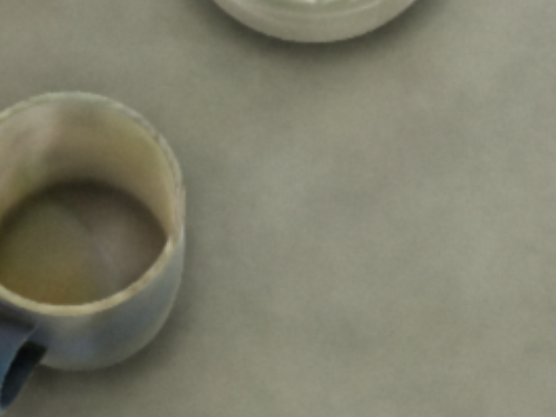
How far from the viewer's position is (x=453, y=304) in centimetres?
118.8

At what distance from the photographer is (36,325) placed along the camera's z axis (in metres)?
1.128

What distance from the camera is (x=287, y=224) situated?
1.196m

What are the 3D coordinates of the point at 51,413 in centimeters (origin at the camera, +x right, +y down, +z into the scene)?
(-6.2, 5.6, 117.9)

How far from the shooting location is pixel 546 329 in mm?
1186

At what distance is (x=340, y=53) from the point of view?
121.1cm

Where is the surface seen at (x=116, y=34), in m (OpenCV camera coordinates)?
(-0.045, -0.049, 1.214)

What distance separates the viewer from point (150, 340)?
1.183m

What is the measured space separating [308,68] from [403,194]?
46mm

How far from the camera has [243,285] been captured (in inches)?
46.85

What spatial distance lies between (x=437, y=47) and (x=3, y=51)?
0.122 meters

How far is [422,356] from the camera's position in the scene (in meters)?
1.183

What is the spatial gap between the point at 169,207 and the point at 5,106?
2.82 inches

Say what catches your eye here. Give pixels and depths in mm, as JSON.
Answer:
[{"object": "mug", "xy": [47, 222], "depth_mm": 1188}]
